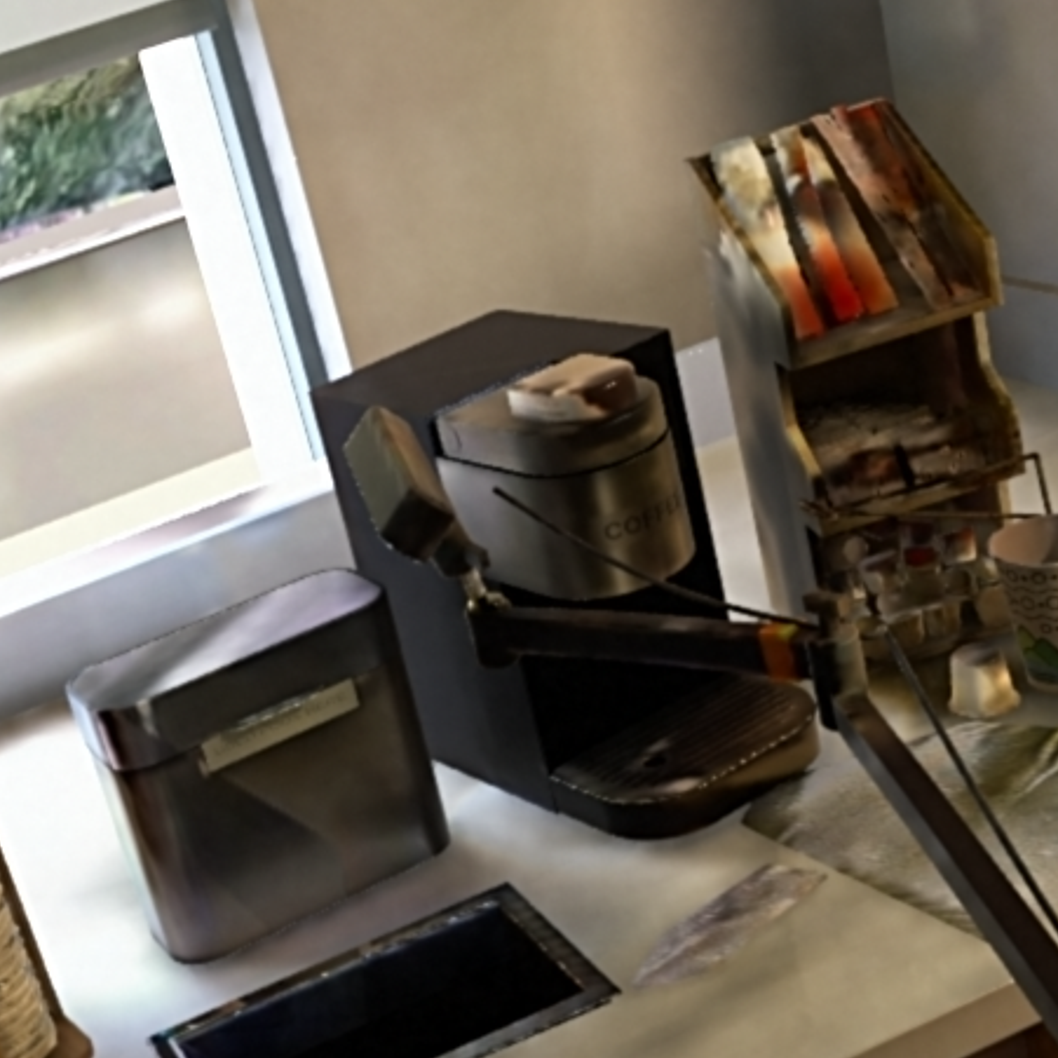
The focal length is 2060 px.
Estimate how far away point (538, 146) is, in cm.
211.2
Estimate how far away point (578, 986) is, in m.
1.381
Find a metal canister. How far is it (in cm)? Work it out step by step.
Location: (214, 770)
Endpoints: (112, 819), (418, 713)
Apparent span = sqrt((418 - 112)^2 + (819 - 713)^2) = 324 px
Real span ≈ 24.2 cm
Distance from the camera = focal length * real span / apparent span = 2060 * 24.2 / 324 = 153.9 cm
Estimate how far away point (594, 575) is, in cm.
143.1
